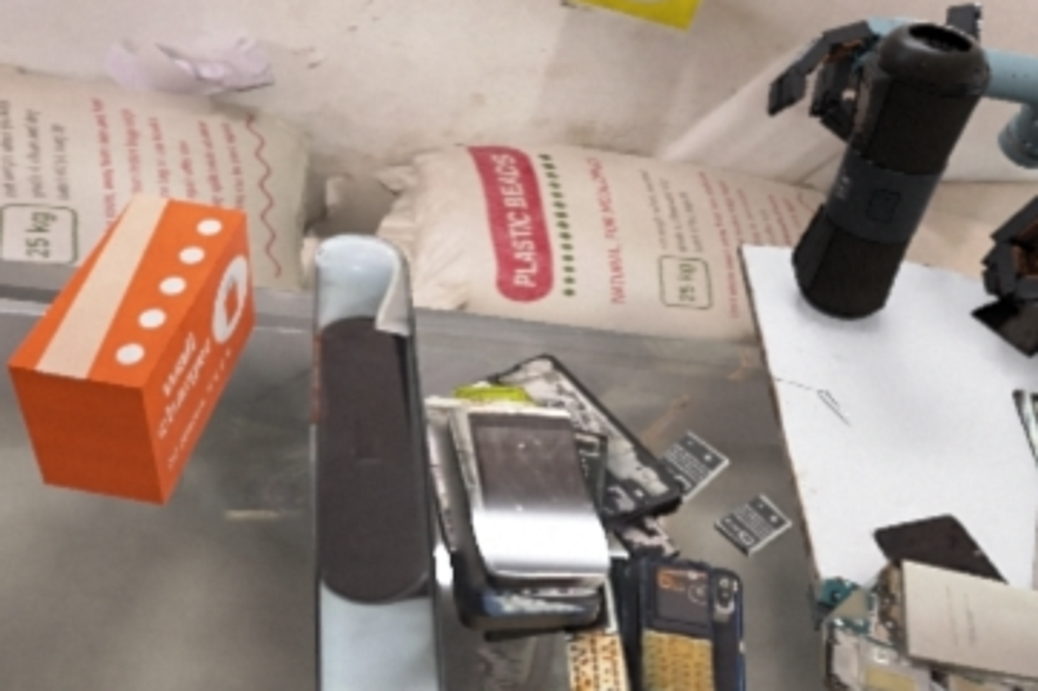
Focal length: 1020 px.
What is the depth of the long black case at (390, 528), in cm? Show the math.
Real span ≈ 7.4 cm
Endpoints: (312, 530), (435, 527)
Span in pixels = √((435 - 312)² + (530 - 527)²) = 123 px
Depth = focal length × real span / span in pixels = 1020 × 7.4 / 123 = 61.4 cm
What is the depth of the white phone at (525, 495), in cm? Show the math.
Real span ≈ 8.6 cm
Endpoints: (467, 510), (587, 480)
Span in pixels = √((587 - 467)² + (510 - 480)²) = 124 px
Depth = focal length × real span / span in pixels = 1020 × 8.6 / 124 = 70.7 cm
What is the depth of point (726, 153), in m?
1.895
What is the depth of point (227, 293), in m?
0.768
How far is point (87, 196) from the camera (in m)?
1.481
